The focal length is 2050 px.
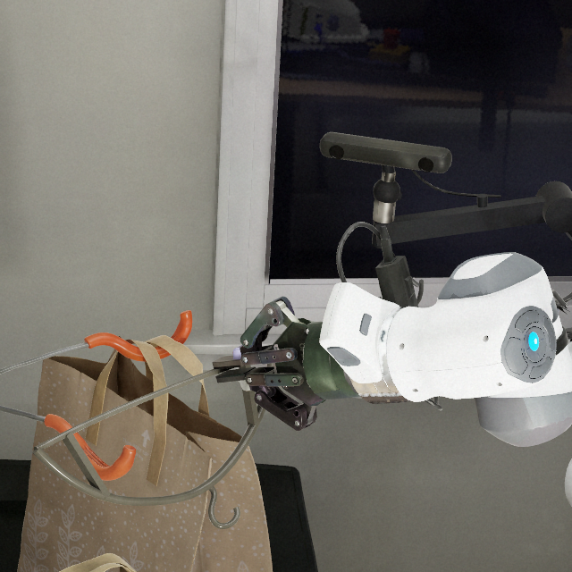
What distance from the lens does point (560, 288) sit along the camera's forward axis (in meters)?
3.824

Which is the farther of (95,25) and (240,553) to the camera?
(95,25)

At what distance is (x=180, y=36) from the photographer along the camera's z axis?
3.558m

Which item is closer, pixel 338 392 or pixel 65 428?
pixel 338 392

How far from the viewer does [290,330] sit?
76.76 inches

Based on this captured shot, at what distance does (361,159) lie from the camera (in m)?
2.644

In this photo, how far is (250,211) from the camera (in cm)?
368.7

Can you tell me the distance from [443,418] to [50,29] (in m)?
1.072

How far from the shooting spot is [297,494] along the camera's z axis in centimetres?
347.4

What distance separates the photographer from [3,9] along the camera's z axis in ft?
11.489

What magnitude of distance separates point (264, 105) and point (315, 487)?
0.795 metres

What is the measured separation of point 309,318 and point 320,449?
0.964 feet

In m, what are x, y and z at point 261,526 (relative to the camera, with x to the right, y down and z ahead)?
(-0.028, 0.275, 2.343)

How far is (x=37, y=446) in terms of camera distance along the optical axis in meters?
1.860

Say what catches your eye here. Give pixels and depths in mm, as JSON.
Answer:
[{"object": "gray clothes hanger", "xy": [250, 407], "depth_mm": 2040}]

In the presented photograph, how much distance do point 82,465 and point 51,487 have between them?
0.595 m

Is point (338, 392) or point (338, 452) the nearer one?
point (338, 392)

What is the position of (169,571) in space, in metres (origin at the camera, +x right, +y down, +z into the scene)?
(-0.132, 0.323, 2.323)
